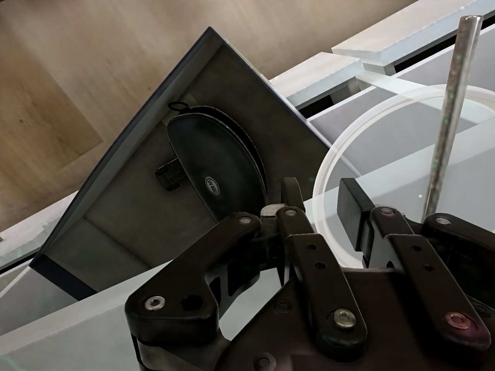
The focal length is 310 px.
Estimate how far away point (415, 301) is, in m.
0.078
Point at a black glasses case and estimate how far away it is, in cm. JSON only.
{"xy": [209, 146], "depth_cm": 30.5}
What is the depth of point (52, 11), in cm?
69.2
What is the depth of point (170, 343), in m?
0.079
